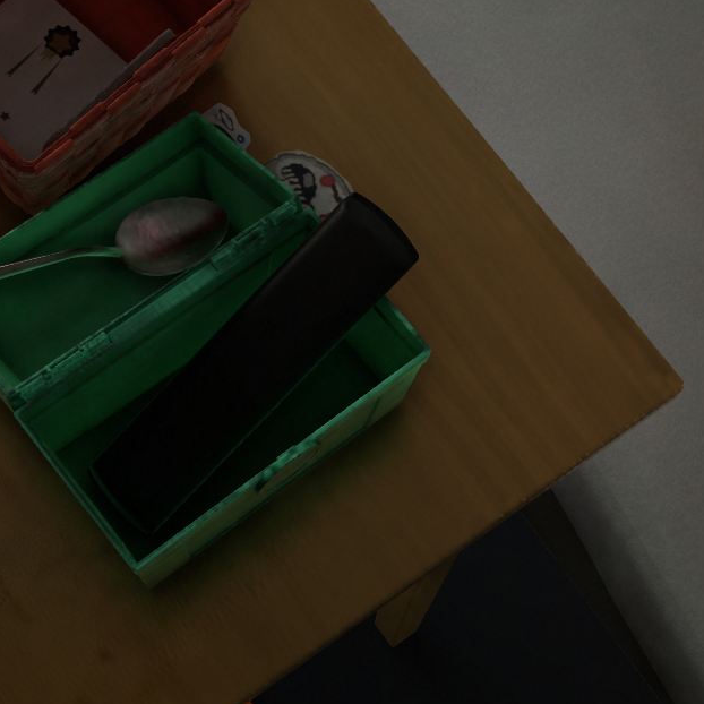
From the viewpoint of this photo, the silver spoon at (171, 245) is 68 cm away.
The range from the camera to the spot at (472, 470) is 66 cm.
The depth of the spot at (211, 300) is 63 cm.
